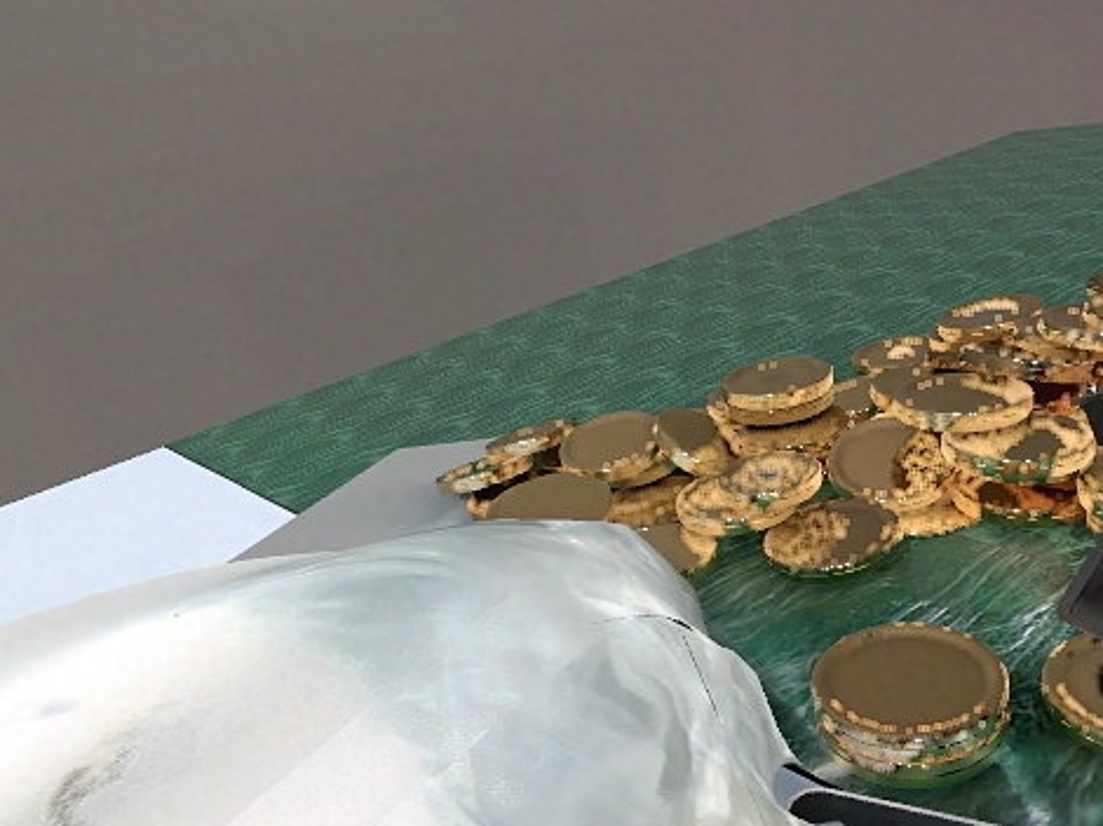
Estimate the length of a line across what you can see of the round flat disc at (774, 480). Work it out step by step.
True size ≈ 5.8 cm
Opposite edges: (718, 488), (820, 474)
Apparent size = √((820 − 718)² + (488 − 474)²) = 103 px
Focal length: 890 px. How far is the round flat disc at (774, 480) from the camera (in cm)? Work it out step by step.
Depth = focal length × true size ÷ apparent size = 890 × 5.8 ÷ 103 = 50.1 cm
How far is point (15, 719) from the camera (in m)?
0.330
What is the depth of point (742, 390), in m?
0.587
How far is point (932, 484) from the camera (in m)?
0.497
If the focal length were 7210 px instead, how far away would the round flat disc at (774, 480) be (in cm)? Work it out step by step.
Depth = focal length × true size ÷ apparent size = 7210 × 5.8 ÷ 103 = 406.0 cm
